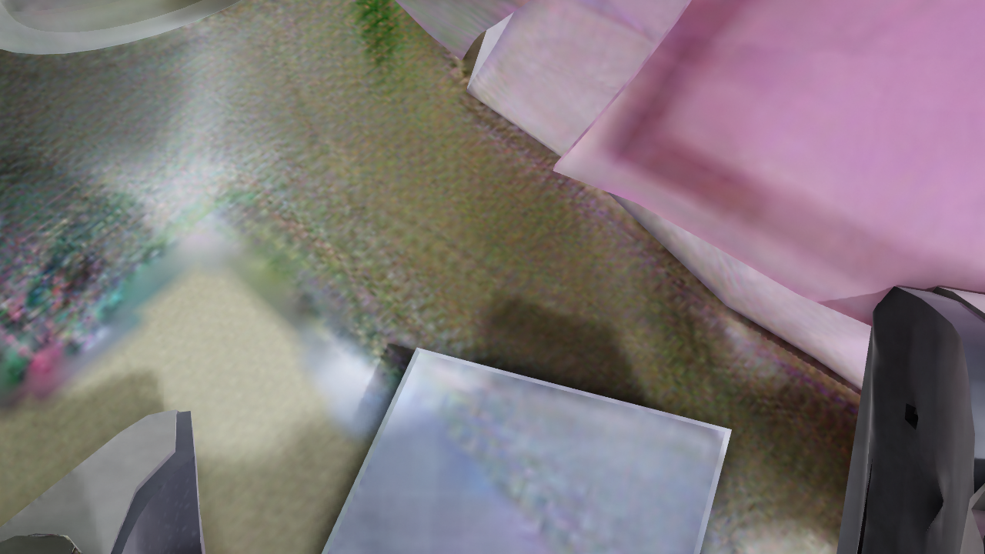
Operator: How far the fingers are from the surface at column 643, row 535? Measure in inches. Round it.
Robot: 1 inch
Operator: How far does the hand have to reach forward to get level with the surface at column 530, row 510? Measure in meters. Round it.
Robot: 0.01 meters
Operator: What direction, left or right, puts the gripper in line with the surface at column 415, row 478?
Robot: Left
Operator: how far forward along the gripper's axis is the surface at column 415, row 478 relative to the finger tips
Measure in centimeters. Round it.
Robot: 1 centimeter
